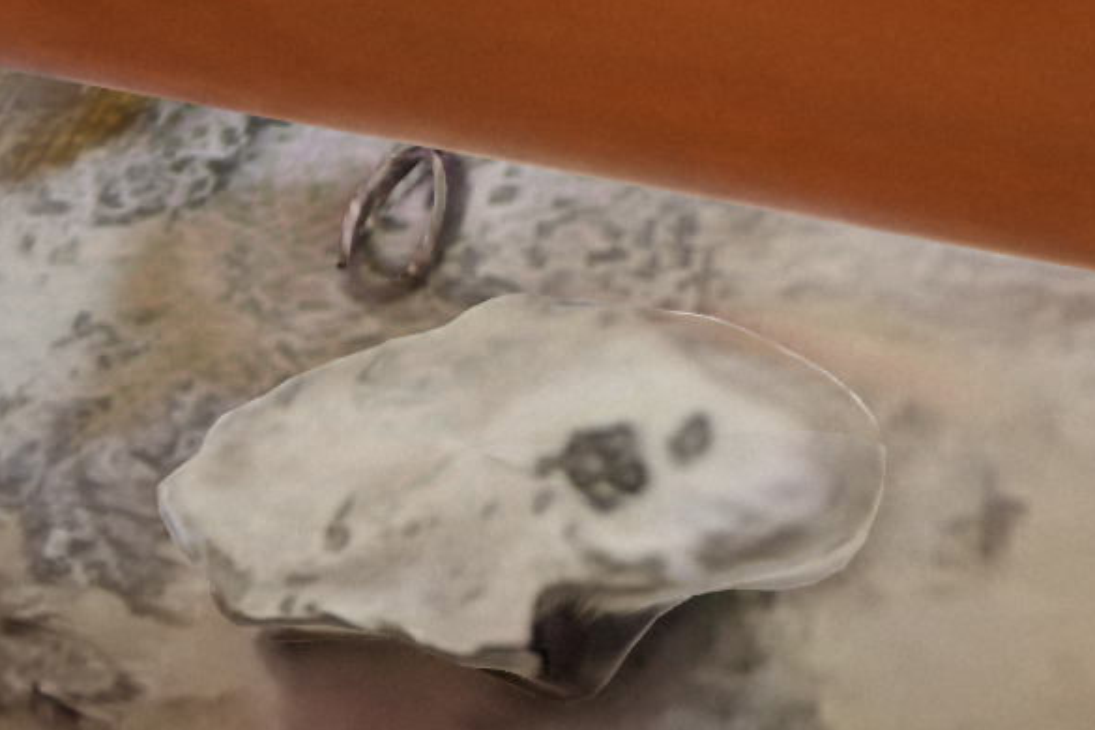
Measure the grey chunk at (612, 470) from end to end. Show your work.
Actual span ≈ 19.8 cm
Endpoints: (228, 619), (840, 382)
Span in the image = √((840 - 228)² + (619 - 382)²) = 656 px
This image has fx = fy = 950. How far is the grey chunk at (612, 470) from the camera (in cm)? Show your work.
Distance = focal length · actual span / span in the image = 950 · 19.8 / 656 = 28.7 cm
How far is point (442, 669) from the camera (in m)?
0.337
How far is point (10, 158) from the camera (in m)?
0.500
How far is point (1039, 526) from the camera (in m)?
0.310
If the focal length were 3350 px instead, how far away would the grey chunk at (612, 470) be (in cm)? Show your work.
Distance = focal length · actual span / span in the image = 3350 · 19.8 / 656 = 101.1 cm
